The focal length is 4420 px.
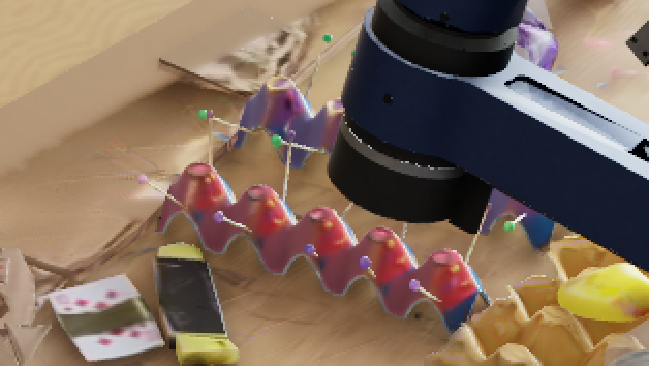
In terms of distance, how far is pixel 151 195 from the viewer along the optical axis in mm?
3013

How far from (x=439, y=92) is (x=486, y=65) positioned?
0.028 meters

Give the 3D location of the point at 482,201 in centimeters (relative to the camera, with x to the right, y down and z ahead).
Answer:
(8.1, 1.0, 227.6)

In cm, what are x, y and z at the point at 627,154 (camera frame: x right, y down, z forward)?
(15.1, -1.4, 221.0)

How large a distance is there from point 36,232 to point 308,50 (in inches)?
11.02

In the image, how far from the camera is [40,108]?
309.8cm

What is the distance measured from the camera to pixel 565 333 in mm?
2838

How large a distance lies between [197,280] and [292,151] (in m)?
0.161

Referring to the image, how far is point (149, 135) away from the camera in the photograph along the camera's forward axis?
307.0 centimetres

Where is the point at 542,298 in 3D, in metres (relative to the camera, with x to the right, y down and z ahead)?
(0.143, 0.076, 2.896)

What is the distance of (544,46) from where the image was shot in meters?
3.120

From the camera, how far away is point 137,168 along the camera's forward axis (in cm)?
303.8

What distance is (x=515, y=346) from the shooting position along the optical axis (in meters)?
2.816

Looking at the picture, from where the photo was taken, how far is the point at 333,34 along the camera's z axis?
3166 millimetres

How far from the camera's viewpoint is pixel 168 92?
3112 millimetres
